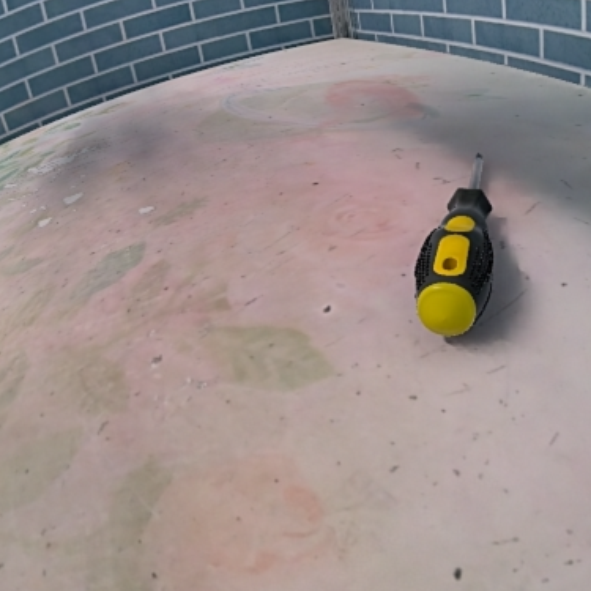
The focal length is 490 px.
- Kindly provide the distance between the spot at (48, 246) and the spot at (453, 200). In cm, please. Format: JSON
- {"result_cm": 23.9}
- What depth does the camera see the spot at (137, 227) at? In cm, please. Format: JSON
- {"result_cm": 27.2}
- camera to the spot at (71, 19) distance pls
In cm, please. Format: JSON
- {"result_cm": 69.0}
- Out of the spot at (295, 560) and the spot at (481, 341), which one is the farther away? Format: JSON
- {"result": "spot at (481, 341)"}
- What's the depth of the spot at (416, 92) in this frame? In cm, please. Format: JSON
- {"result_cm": 40.4}
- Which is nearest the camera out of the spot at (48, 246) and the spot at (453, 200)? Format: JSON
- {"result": "spot at (453, 200)"}
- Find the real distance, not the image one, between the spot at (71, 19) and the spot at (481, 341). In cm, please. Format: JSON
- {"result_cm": 85.2}
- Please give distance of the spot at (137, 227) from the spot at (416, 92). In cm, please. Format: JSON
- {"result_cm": 27.7}
